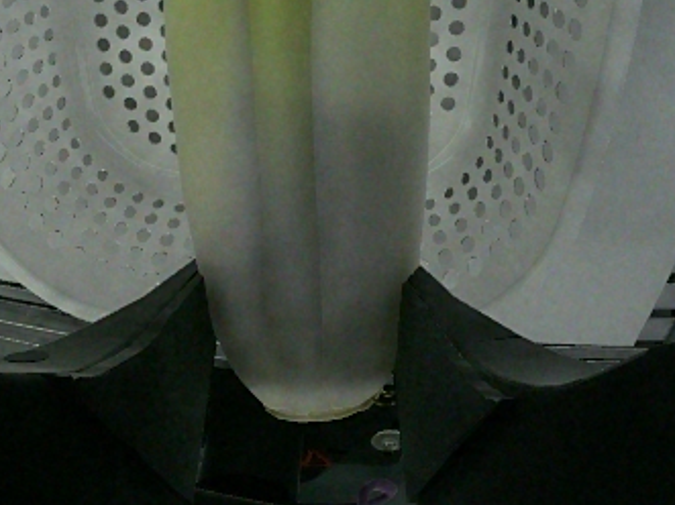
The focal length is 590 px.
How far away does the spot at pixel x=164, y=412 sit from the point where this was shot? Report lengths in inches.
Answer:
~3.9 in.
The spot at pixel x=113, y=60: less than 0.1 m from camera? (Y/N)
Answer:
N.
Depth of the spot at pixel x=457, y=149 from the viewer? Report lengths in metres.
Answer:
~0.271 m.
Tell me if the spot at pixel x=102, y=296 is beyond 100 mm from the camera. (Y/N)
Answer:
Y.
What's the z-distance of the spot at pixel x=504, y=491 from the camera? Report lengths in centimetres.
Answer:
~6.5 cm.
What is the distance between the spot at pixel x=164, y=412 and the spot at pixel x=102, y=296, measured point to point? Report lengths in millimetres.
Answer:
~154 mm.
